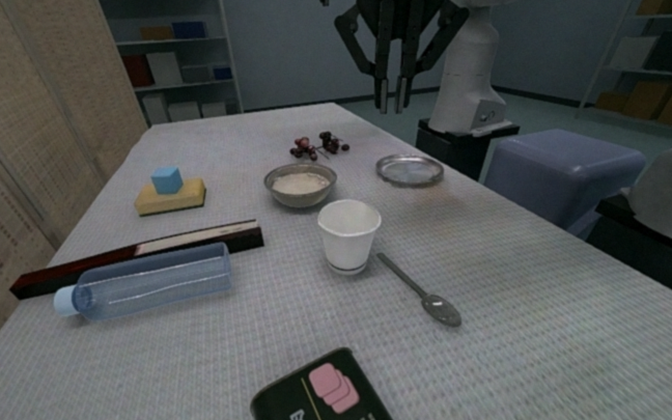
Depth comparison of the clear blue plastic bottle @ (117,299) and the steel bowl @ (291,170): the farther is the steel bowl.
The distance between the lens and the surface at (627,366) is 26.9 cm.
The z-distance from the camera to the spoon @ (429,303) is 32.1 cm.
